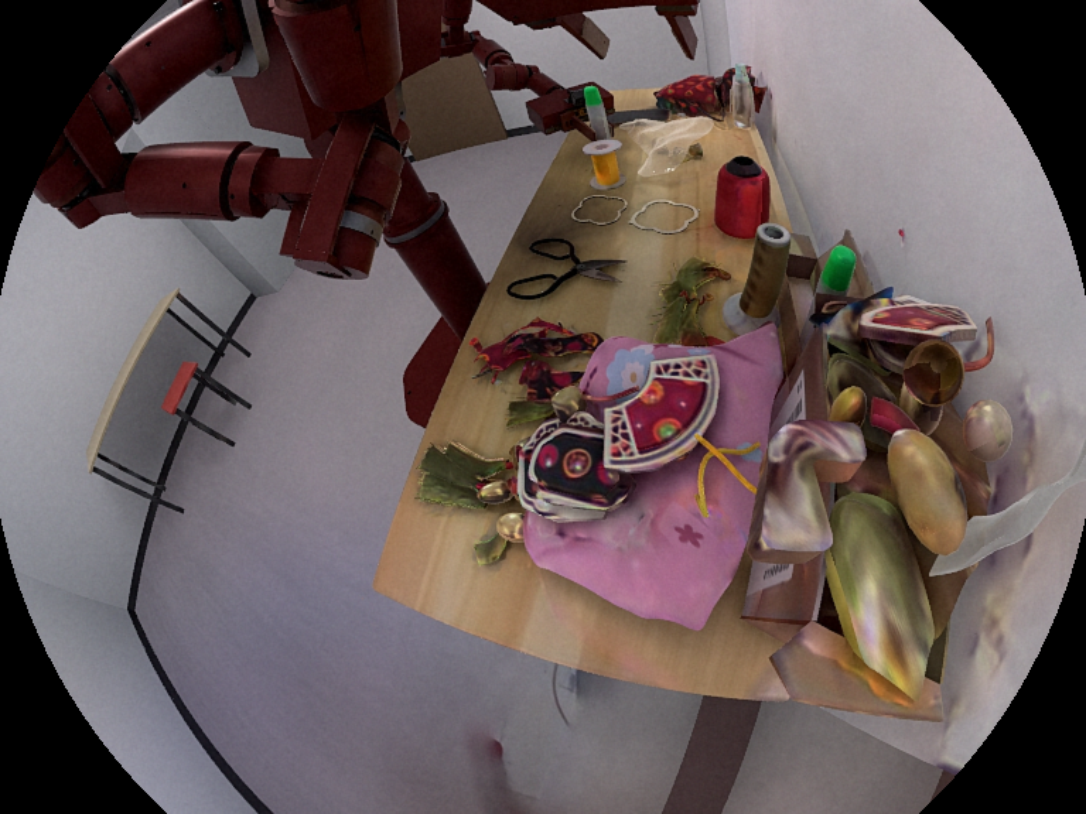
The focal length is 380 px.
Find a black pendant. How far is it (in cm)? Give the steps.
Location: (590, 484)
Edges: (577, 508), (589, 426)
Apparent size = sqrt((589 - 577)^2 + (508 - 426)^2) = 83 px
Actual size ≈ 6.0 cm
Distance = focal length * actual size / apparent size = 380 * 6.0 / 83 = 27.5 cm
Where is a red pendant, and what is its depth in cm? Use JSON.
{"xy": [926, 317], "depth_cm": 12.6}
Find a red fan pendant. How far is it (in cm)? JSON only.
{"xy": [639, 420], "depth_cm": 25.0}
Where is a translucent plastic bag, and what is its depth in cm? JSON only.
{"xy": [655, 137], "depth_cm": 51.1}
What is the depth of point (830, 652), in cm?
10.5
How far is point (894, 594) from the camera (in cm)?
9.3
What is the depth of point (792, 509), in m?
0.116
